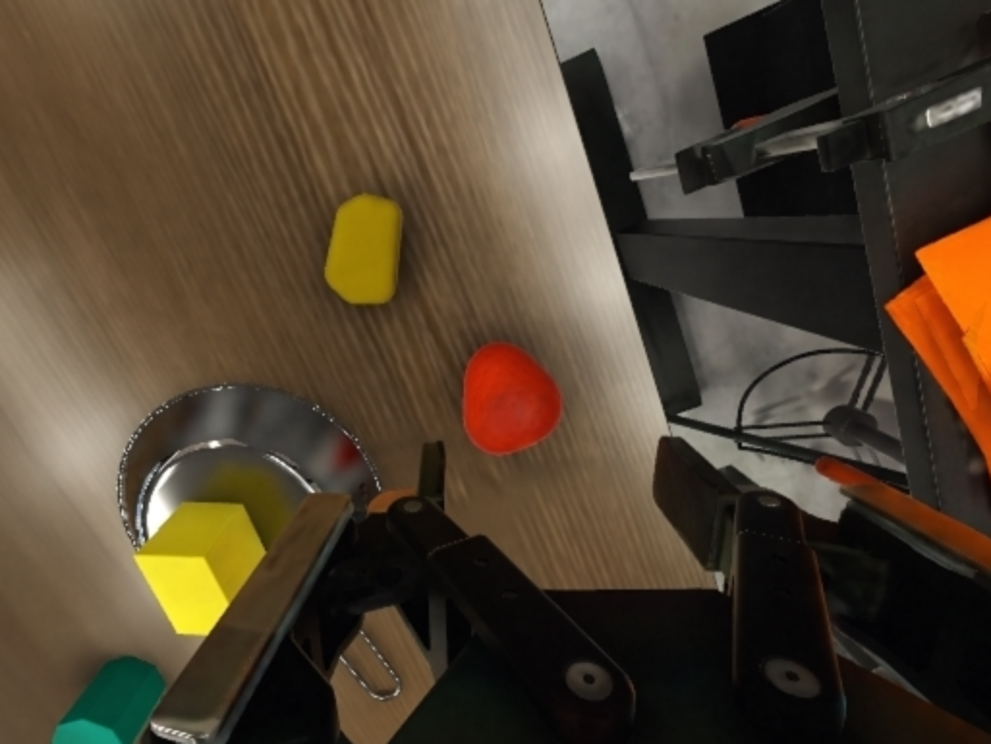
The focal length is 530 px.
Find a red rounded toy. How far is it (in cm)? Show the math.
Location: (518, 399)
Endpoints: (512, 343), (512, 451)
Size in the image = 451 − 343 = 108 px
Actual size ≈ 4.4 cm
Distance from the camera = focal length × actual size / size in the image = 530 × 4.4 / 108 = 21.6 cm
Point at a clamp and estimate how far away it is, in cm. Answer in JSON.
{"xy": [738, 147], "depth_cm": 24.7}
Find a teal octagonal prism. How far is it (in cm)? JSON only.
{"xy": [109, 735], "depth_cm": 26.3}
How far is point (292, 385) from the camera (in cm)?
24.7
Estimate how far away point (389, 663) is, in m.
0.292
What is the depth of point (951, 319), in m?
0.213
